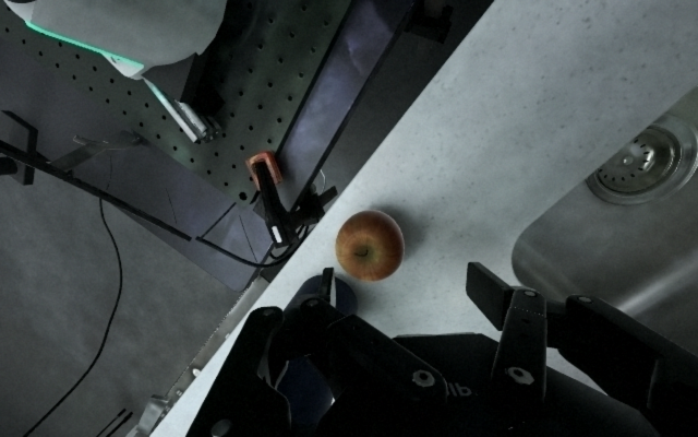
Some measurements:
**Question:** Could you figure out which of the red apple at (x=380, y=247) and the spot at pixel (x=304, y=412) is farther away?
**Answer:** red apple at (x=380, y=247)

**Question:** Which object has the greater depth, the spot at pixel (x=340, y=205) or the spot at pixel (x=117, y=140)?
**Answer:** spot at pixel (x=117, y=140)

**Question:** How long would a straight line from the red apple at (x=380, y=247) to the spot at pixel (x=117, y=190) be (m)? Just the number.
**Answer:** 0.395

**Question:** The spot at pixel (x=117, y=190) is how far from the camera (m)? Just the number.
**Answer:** 0.371

